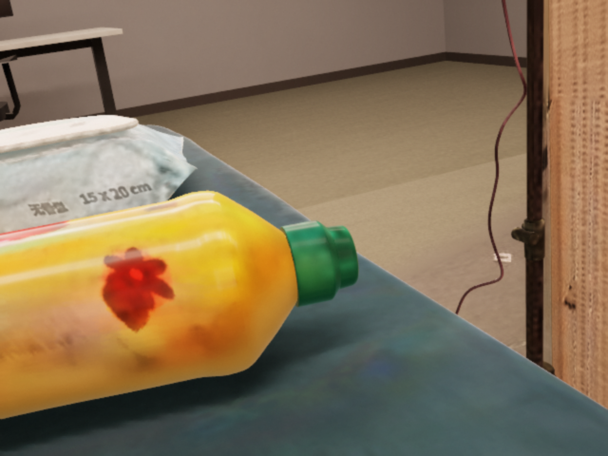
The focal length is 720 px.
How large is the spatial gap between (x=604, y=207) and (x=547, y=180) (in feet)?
0.50

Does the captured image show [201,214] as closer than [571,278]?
Yes

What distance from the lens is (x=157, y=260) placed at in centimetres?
21.2

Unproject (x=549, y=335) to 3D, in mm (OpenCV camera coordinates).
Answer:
(464, 204, 1353)

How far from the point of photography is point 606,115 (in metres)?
1.07

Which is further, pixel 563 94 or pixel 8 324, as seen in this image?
pixel 563 94

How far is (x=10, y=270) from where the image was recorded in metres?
0.21

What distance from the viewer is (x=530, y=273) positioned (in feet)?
3.25

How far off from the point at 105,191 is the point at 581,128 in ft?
2.99

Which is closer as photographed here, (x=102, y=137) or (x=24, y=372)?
(x=24, y=372)

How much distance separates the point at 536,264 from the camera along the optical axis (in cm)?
98.4

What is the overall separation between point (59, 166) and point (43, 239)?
0.22m

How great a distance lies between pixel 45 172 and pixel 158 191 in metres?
0.07

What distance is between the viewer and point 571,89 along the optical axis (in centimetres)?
114.0

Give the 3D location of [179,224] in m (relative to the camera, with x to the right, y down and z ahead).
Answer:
(-0.038, -0.001, 0.219)

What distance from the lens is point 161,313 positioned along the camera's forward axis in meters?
0.21

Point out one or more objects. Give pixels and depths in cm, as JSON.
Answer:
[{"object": "dark metal stand", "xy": [534, 292], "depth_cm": 99.8}, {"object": "yellow bottle", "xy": [60, 289], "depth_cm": 20.7}]

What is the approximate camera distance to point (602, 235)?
3.724ft
